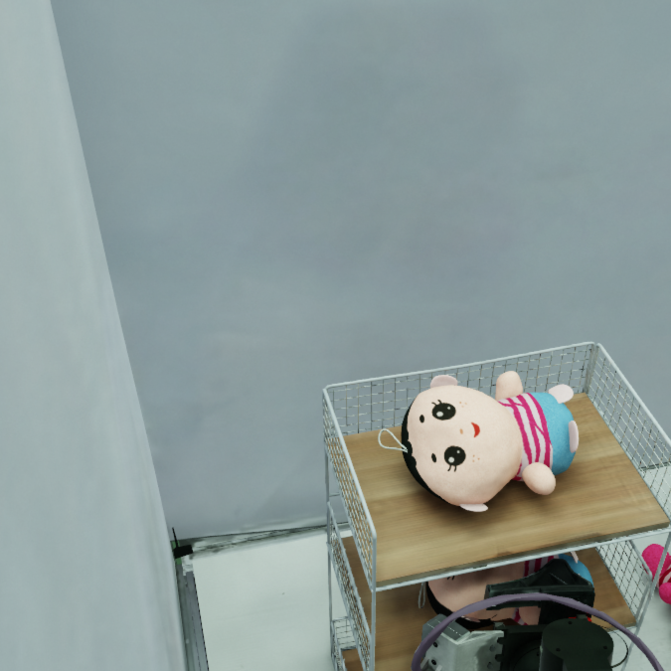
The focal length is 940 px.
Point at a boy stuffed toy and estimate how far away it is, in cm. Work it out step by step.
Position in the image: (521, 428)
Edge pixels: (383, 447), (578, 436)
Size in the image = √((578 − 383)² + (447 − 436)²) = 195 px
Actual size ≈ 18.6 cm
Distance from the camera = focal length × actual size ÷ size in the image = 940 × 18.6 ÷ 195 = 89.7 cm
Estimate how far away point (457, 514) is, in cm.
91.2
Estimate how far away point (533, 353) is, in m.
0.98
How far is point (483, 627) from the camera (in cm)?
100.8
